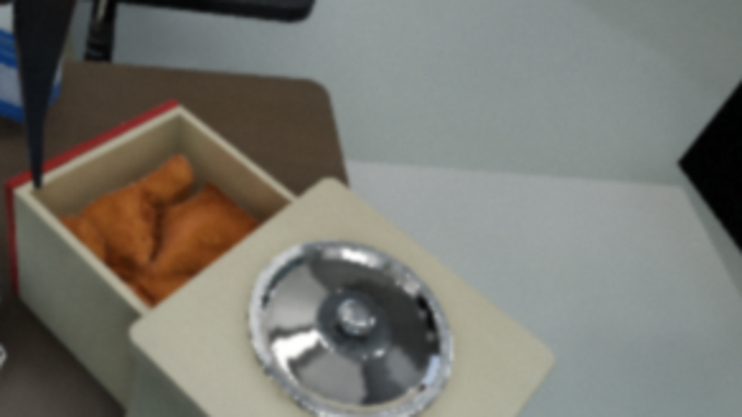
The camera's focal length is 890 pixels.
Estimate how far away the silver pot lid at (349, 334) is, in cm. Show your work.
Actual size ≈ 9.7 cm
Edge pixels: (274, 259), (424, 409)
Apparent size = √((424 - 274)² + (409 - 259)²) = 212 px
Distance = focal length · actual size / apparent size = 890 · 9.7 / 212 = 40.7 cm
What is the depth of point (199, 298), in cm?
40.9
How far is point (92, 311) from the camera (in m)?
0.447
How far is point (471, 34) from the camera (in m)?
2.052
